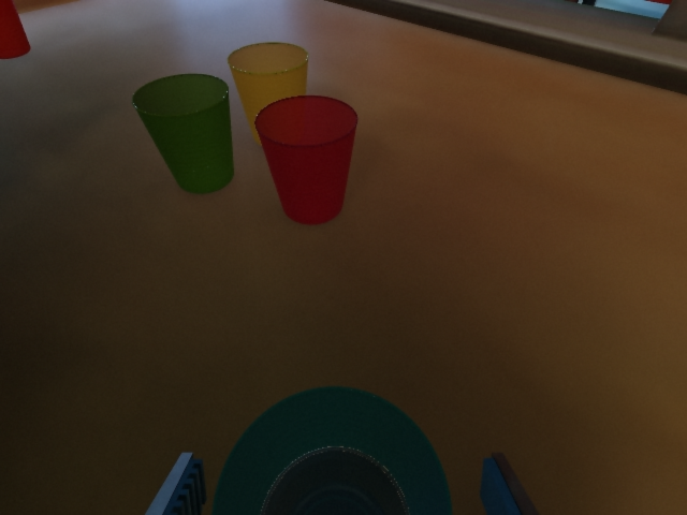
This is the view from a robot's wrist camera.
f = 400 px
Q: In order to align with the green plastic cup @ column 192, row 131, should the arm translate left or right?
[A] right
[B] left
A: B
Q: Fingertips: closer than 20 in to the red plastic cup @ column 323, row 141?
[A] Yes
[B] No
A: A
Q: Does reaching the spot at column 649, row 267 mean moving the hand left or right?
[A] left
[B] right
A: B
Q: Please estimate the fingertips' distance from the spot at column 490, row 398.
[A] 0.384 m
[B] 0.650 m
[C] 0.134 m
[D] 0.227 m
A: C
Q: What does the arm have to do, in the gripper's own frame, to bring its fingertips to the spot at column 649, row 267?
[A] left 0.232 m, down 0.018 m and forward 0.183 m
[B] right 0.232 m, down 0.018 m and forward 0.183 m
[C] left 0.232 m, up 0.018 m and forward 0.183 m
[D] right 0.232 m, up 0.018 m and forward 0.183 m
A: D
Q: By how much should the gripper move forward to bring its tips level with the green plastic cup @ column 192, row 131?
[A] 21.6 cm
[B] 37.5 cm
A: A
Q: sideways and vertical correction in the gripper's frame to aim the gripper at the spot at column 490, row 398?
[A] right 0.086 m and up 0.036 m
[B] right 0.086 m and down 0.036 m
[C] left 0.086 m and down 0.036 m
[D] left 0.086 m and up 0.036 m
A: B
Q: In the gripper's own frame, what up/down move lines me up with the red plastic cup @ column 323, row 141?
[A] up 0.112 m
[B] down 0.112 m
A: A
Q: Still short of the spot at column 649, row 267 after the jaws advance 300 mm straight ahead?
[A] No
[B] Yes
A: A
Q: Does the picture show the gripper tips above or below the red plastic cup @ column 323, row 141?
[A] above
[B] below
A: B
